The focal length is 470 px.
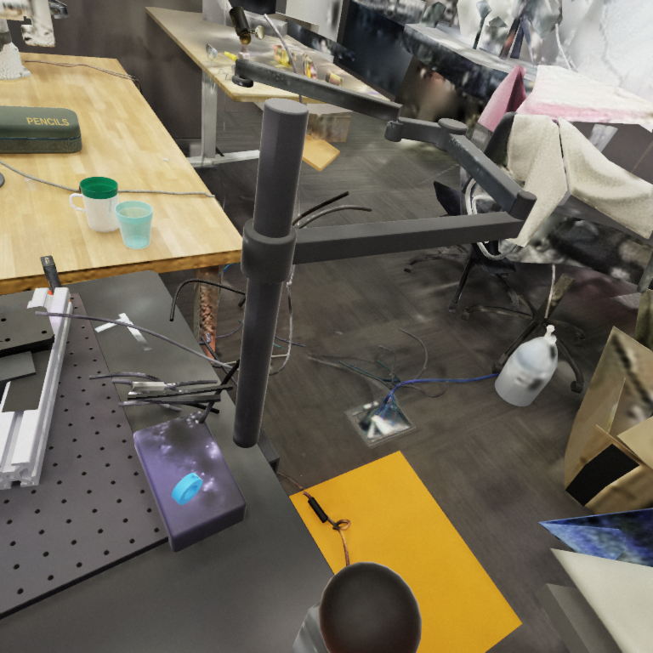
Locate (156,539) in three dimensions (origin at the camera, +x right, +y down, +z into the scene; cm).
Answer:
(-18.1, 22.7, 49.8)

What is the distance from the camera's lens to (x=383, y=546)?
4.493 feet

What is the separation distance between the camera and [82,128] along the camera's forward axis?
1442mm

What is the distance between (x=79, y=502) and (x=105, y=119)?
4.626 feet

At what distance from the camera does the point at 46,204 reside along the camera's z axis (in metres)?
1.09

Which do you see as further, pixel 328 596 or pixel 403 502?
pixel 403 502

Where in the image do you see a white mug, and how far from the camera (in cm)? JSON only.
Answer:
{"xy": [98, 198], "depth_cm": 99.2}

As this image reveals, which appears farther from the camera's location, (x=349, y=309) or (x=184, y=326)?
(x=349, y=309)

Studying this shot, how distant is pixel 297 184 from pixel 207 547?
0.39 m

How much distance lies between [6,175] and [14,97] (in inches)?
22.65

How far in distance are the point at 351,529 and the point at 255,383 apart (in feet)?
3.35

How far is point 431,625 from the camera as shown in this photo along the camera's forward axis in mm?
1233

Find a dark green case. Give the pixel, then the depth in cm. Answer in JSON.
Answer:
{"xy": [51, 139], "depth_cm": 125.2}

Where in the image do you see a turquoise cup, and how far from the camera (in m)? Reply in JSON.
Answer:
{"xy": [135, 229], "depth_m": 0.988}

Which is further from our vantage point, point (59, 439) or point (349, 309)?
point (349, 309)

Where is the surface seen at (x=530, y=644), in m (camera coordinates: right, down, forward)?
(0.540, 0.842, 1.243)

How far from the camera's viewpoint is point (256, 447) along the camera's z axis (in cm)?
61.8

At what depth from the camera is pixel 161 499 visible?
0.51m

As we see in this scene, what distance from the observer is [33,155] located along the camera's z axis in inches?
49.64

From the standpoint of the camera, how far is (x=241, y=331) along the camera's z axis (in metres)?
1.95
